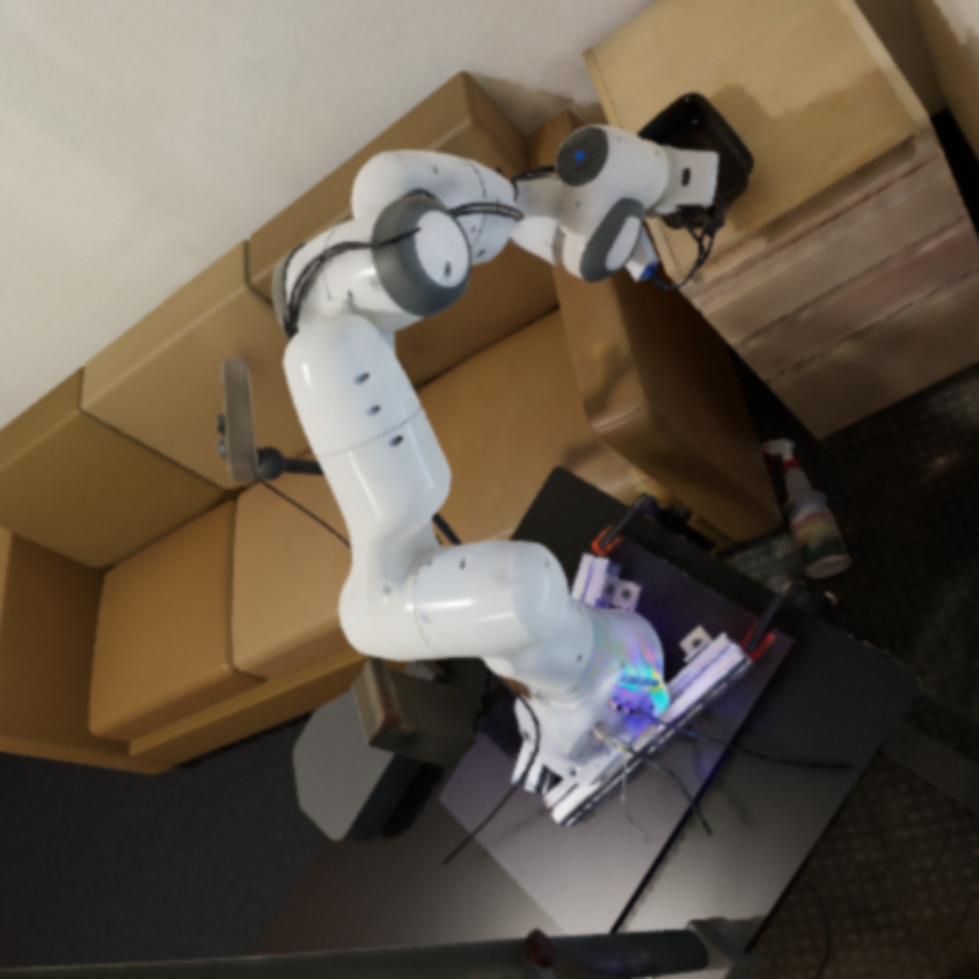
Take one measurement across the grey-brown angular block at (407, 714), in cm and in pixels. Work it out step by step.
Physical size ≈ 17.7 cm
Opposite edges: (354, 693), (476, 742)
Size in pixels = √((476 − 354)² + (742 − 693)²) = 131 px
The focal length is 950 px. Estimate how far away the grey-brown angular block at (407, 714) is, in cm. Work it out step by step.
Distance = focal length × physical size ÷ size in pixels = 950 × 17.7 ÷ 131 = 128.4 cm
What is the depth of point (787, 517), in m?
1.971
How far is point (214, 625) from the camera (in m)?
2.340
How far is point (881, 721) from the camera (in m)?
1.046
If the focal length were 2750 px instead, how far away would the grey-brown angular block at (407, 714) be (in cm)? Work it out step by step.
Distance = focal length × physical size ÷ size in pixels = 2750 × 17.7 ÷ 131 = 371.6 cm
